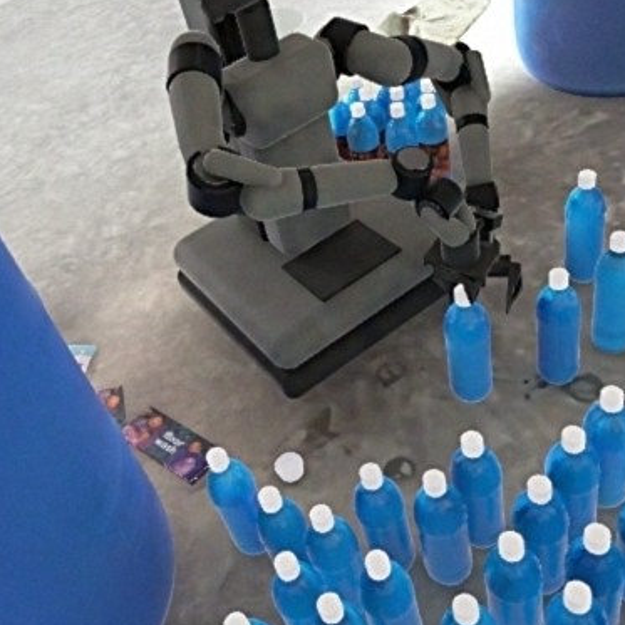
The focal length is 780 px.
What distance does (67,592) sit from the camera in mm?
1023

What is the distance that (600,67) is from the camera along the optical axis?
2019 millimetres

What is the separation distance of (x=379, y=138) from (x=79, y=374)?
1.132m

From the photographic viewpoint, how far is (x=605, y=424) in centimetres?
115.6

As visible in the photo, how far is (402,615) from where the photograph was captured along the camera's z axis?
42.19 inches

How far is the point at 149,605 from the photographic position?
1204 millimetres

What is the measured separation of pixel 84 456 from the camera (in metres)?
1.027

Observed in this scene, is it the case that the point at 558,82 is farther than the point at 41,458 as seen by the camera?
Yes

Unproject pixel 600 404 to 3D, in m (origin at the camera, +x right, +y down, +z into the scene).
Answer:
(0.420, 0.133, 1.155)

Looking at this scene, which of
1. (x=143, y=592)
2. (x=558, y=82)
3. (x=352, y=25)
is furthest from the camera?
(x=558, y=82)

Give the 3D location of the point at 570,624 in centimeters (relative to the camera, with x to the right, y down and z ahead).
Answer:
(31.3, 37.9, 97.3)

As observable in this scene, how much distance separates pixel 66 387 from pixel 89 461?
0.362 ft

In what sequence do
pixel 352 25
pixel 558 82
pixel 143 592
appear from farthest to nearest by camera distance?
1. pixel 558 82
2. pixel 352 25
3. pixel 143 592

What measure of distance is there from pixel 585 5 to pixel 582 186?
681 millimetres

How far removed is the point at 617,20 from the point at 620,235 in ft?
2.745

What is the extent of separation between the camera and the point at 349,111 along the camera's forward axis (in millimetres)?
1940

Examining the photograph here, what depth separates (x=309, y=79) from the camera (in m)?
1.323

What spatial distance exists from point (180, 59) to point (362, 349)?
2.211 feet

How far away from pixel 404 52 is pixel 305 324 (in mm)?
519

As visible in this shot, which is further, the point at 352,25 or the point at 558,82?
the point at 558,82

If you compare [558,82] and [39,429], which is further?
[558,82]

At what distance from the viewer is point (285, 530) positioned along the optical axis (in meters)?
1.153

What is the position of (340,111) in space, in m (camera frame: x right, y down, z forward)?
(0.071, -0.505, 1.930)
